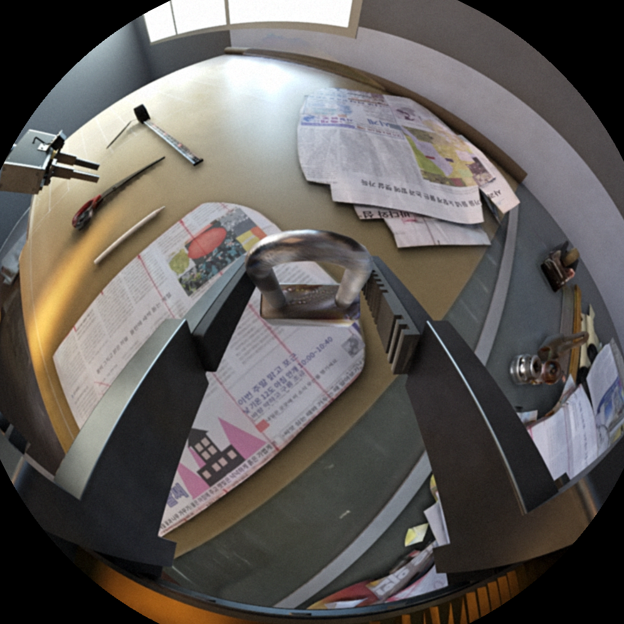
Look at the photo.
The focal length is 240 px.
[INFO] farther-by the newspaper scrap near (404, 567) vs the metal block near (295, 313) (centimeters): 2.6
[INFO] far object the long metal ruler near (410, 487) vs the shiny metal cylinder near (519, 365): shiny metal cylinder
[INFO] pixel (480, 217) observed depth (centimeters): 29.3
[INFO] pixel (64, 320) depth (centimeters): 23.3
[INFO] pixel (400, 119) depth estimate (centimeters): 40.5
